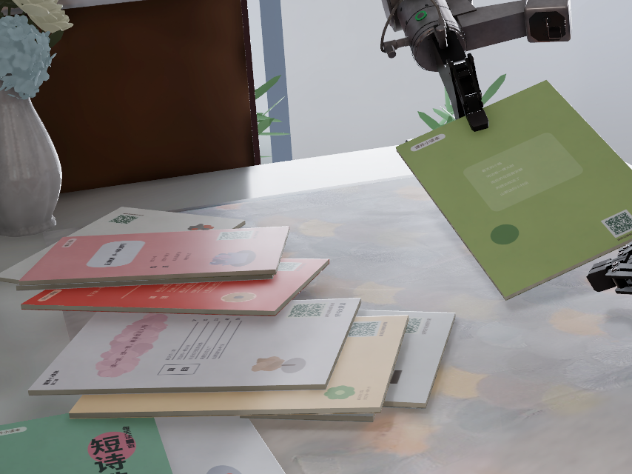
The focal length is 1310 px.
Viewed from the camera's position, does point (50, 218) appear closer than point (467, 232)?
No

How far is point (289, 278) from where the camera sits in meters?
1.190

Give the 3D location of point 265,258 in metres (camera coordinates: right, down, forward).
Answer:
(-0.048, 0.020, 1.226)

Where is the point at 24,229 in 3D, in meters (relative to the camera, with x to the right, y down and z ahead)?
(-0.317, -0.008, 1.419)

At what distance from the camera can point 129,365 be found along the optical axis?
3.418 feet

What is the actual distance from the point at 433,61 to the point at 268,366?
51.0cm

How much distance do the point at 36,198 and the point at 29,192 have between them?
12 mm

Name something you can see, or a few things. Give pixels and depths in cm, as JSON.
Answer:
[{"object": "beige book", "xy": [372, 341], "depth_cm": 104.4}, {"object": "green book", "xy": [536, 182], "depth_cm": 121.4}, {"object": "pink book", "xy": [94, 257], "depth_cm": 127.0}, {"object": "vase", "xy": [21, 136], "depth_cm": 138.1}, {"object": "flower bouquet", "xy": [4, 51], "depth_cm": 134.6}, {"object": "red book", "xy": [230, 301], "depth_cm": 112.8}]

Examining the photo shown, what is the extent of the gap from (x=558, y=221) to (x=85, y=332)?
0.430 meters

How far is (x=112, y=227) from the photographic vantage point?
141.3 cm

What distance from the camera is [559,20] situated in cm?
137.7

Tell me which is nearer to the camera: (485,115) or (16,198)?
(485,115)

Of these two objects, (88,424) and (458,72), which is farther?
(458,72)

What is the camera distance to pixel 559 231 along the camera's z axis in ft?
3.816

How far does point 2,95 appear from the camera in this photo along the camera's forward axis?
1372 millimetres

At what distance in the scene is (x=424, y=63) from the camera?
4.590ft

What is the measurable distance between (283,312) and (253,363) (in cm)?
10.1

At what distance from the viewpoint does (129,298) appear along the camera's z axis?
1155 mm
